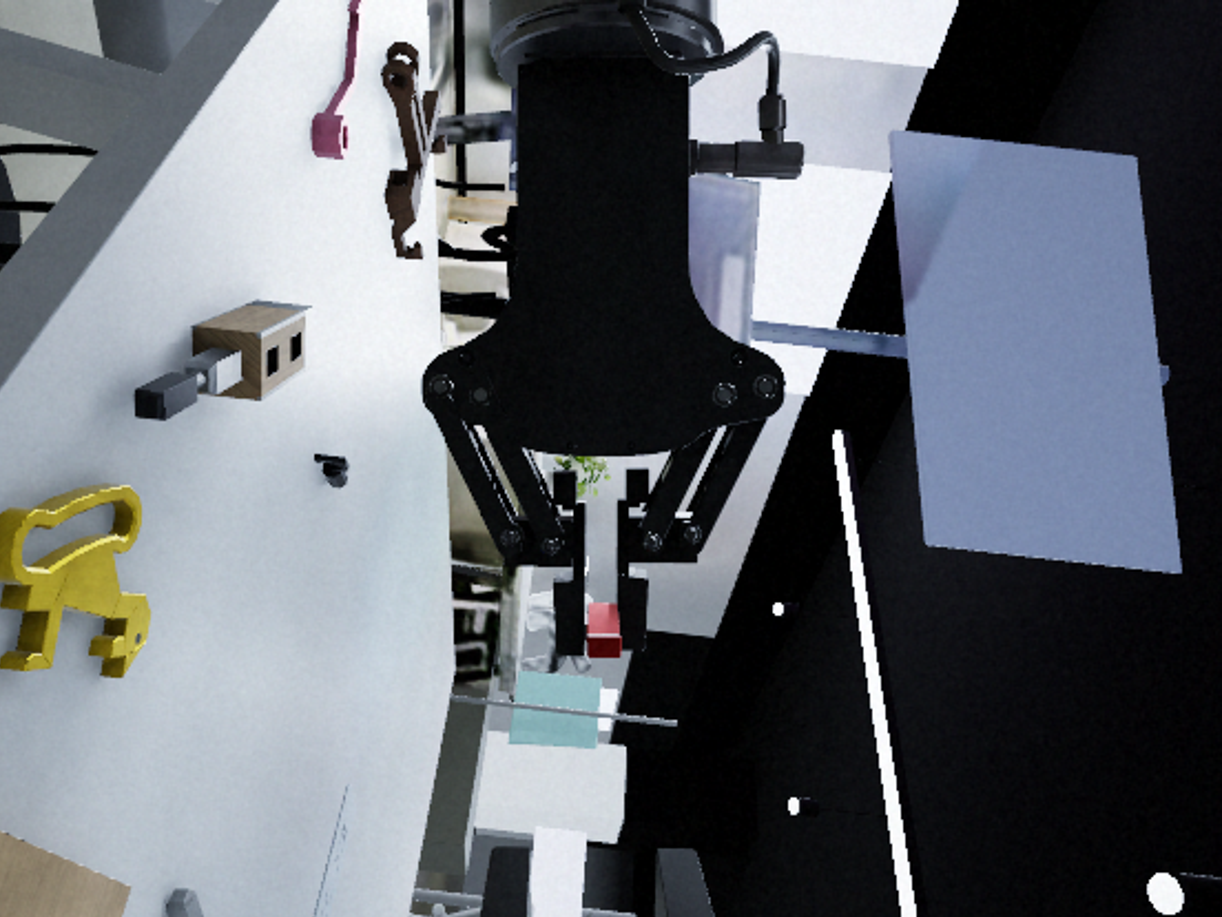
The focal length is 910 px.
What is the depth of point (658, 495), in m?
0.228
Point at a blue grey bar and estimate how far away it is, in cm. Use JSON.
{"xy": [180, 913], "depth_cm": 40.0}
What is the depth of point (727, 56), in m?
0.186
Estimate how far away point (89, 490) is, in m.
0.287
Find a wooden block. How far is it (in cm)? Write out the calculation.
Pixel: (224, 357)
Edge pixels: (215, 316), (232, 398)
Apparent span = sqrt((232 - 215)**2 + (398 - 316)**2) = 84 px
Actual span ~ 3.4 cm
Depth = focal length * actual span / apparent span = 910 * 3.4 / 84 = 36.8 cm
